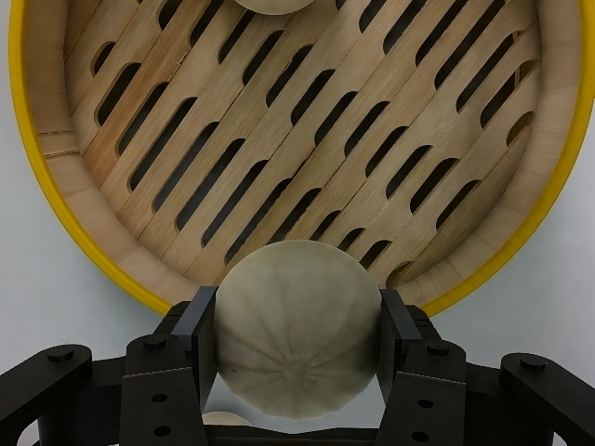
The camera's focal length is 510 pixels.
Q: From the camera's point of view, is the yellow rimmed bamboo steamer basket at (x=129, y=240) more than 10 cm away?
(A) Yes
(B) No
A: A
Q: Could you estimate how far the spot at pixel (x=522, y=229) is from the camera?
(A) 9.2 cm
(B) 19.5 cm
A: B
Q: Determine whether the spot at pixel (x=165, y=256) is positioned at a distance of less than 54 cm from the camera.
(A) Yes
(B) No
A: A
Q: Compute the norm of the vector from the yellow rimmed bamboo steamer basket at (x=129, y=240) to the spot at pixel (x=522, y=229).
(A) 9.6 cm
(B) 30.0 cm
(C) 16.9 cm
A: C
